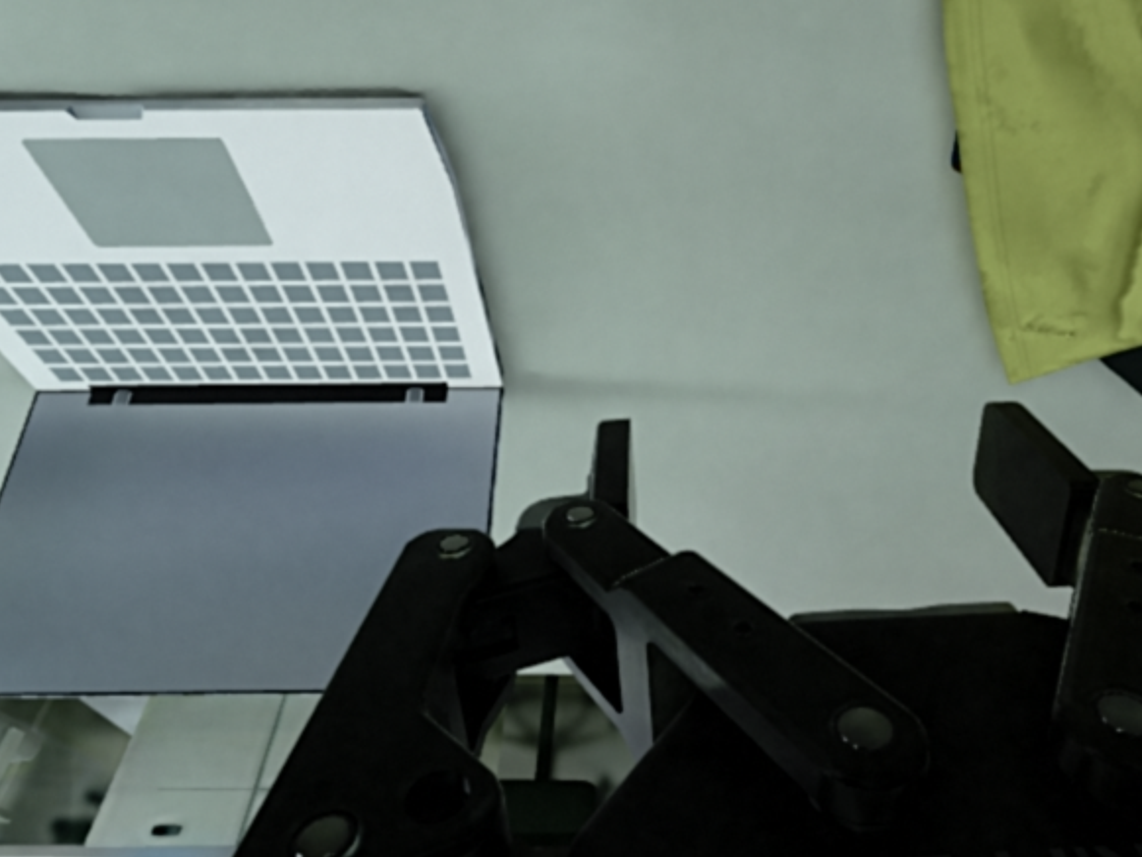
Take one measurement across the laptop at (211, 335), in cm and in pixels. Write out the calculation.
Actual size: about 40.2 cm
Edge pixels: (210, 100), (214, 695)
Size in the image = sqrt((214 - 210)^2 + (695 - 100)^2) = 595 px
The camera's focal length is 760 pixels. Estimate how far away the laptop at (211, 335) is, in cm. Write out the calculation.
Depth = focal length * actual size / size in the image = 760 * 40.2 / 595 = 51.3 cm
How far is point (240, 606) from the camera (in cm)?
56.7
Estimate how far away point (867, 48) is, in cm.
44.5
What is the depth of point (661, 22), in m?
0.433
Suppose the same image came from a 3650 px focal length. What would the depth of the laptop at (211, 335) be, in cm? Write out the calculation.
Depth = focal length * actual size / size in the image = 3650 * 40.2 / 595 = 246.6 cm
